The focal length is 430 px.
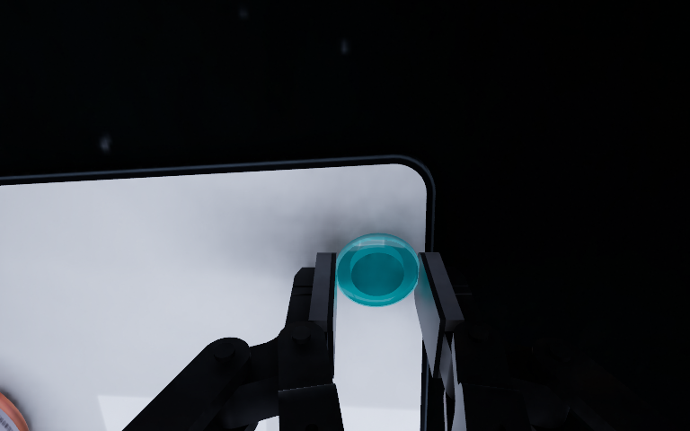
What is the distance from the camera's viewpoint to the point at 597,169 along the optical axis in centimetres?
14.9

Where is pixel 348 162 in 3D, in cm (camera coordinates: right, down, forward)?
(0.1, -1.8, 14.2)

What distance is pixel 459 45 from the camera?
0.130 meters

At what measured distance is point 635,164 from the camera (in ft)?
0.487

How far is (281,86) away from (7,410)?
0.187 metres

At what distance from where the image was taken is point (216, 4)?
12.5cm

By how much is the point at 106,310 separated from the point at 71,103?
80 mm

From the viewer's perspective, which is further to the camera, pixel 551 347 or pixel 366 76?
pixel 366 76

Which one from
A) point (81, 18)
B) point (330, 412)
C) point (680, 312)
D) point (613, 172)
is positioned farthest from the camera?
point (680, 312)

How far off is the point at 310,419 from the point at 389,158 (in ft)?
0.279

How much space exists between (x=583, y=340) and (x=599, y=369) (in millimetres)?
98

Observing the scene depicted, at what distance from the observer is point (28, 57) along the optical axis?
131mm

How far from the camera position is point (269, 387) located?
0.106 metres

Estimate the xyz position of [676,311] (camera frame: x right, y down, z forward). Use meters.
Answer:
(0.137, 0.040, 0.179)

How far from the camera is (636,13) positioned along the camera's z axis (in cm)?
12.6

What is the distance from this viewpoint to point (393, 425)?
204 millimetres

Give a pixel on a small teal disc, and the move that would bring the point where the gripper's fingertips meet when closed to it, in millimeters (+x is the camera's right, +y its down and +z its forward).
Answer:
(377, 255), offset (0, -11, -4)

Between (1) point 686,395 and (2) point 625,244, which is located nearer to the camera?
(2) point 625,244
